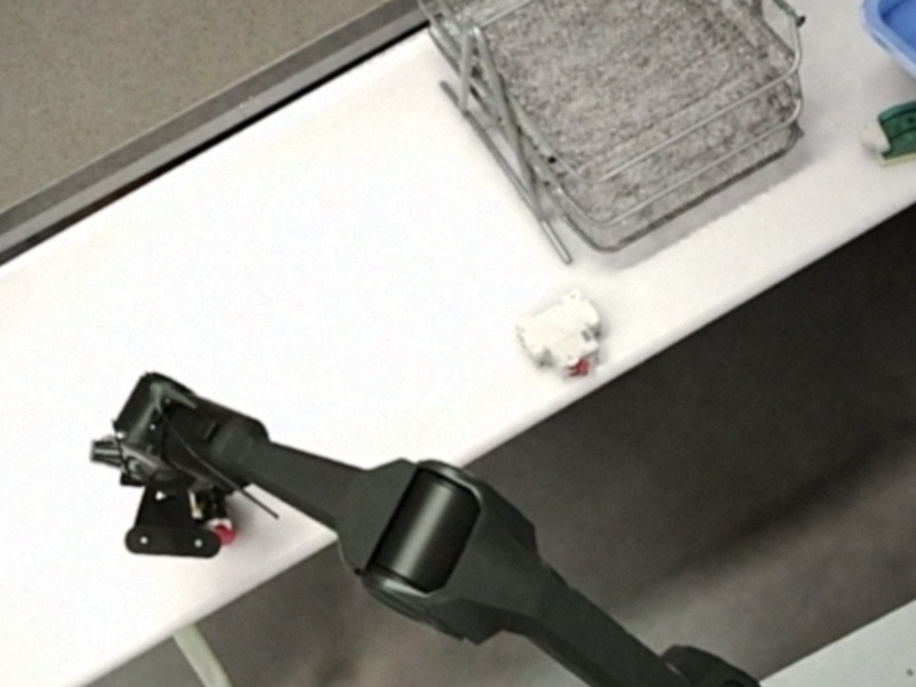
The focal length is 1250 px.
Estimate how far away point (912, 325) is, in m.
1.953
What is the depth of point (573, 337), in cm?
123.8
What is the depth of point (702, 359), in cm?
200.0
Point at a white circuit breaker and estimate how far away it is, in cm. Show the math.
Location: (549, 342)
Edges: (530, 359), (601, 322)
Size in the image = √((601 − 530)² + (359 − 322)²) = 80 px
Real size ≈ 8.0 cm
Distance from the camera = focal length × real size / size in the image = 1250 × 8.0 / 80 = 125.0 cm
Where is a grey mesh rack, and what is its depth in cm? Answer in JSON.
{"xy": [760, 87], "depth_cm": 118.5}
